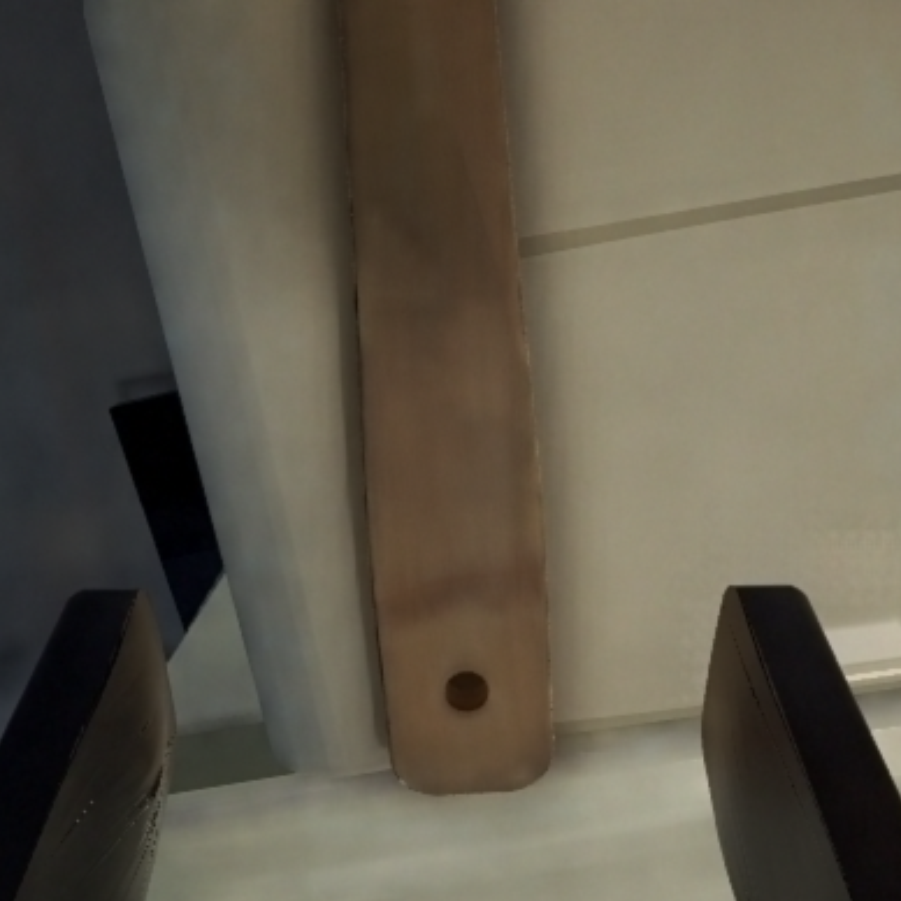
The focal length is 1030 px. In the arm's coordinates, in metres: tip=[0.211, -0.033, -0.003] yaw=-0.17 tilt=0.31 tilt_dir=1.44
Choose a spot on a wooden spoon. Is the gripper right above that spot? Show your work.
Wooden spoon: at (470, 572)
Spot straight below the gripper: (450, 495)
Error right in the image ≈ 0.003 m
Error up in the image ≈ -0.012 m
Image right, in the arm's axes = (cos(yaw), sin(yaw)) = (cos(-0.17), sin(-0.17)) = (0.986, -0.169)
Image up, in the arm's axes = (-sin(yaw), cos(yaw)) = (0.169, 0.986)
Move = error right · image right + error up · image up = 0.003 · (0.986, -0.169) + (-0.012) · (0.169, 0.986) = (0.001, -0.012) m
Goal = tip + move = (0.211, -0.033) + (0.001, -0.012) = (0.212, -0.045) m
Length of the move = √(0.001² + (-0.012)²) = 0.012 m
Lined up (within 0.02 m)? 0.012 < 0.02, so yes
